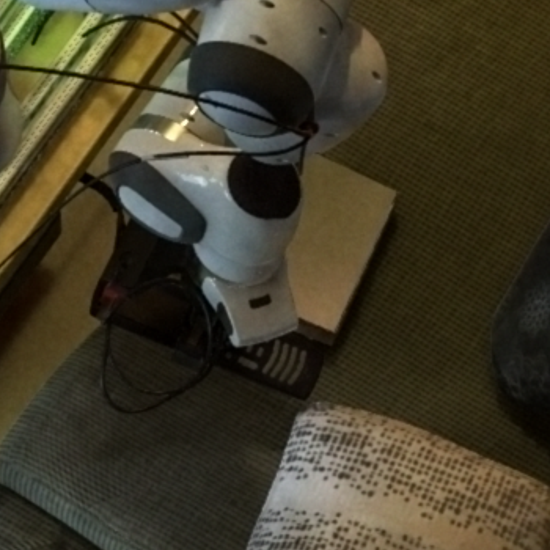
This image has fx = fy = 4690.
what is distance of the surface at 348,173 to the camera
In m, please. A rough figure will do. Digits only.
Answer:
4.6
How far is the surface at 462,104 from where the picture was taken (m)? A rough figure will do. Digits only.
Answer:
4.7
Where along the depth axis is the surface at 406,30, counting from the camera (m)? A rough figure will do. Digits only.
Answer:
4.7
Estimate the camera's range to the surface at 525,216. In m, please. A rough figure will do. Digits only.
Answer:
4.7
